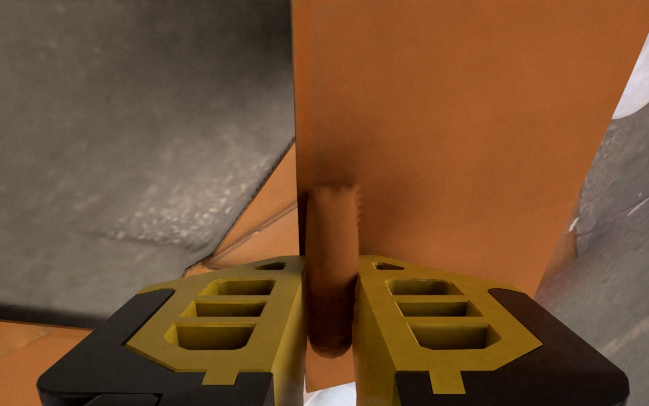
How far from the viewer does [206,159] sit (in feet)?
0.960

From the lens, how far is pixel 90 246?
29.2 centimetres

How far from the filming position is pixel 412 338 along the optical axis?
0.083m

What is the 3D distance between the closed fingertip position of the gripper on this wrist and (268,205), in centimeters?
19.4

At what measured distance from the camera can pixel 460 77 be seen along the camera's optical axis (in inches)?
4.08

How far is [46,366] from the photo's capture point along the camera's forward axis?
309 mm

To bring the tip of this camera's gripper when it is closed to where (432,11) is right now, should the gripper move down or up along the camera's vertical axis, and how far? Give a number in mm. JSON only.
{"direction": "up", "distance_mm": 43}

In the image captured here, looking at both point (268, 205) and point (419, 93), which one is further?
point (268, 205)

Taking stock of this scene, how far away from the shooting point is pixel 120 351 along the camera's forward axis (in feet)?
0.258

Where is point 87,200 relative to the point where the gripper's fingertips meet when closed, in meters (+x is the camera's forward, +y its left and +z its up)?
(0.138, 0.100, 0.017)

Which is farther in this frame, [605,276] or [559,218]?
[605,276]

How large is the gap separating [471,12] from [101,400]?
0.071 meters

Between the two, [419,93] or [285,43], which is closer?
[419,93]

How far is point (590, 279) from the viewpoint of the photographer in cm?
61.3

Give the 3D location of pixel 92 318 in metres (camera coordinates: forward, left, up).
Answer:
(0.321, 0.114, -0.057)

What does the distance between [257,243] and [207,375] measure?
10.65 inches

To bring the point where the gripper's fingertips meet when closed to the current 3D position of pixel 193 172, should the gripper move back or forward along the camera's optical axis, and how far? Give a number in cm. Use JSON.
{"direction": "forward", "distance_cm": 15.7}

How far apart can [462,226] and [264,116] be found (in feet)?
0.562

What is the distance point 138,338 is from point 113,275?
0.240 meters

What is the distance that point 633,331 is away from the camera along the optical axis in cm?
78.8

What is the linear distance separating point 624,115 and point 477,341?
363 mm

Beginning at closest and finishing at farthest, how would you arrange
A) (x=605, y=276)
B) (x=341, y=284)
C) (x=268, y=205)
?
(x=341, y=284) → (x=268, y=205) → (x=605, y=276)

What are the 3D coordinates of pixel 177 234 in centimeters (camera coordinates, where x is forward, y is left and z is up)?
(31.3, 7.0, -1.5)

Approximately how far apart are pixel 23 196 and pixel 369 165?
194 millimetres

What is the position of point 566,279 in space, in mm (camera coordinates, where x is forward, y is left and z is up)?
(584, -215, -68)

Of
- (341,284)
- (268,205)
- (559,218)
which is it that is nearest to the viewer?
(341,284)

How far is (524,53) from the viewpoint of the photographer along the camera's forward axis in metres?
0.104
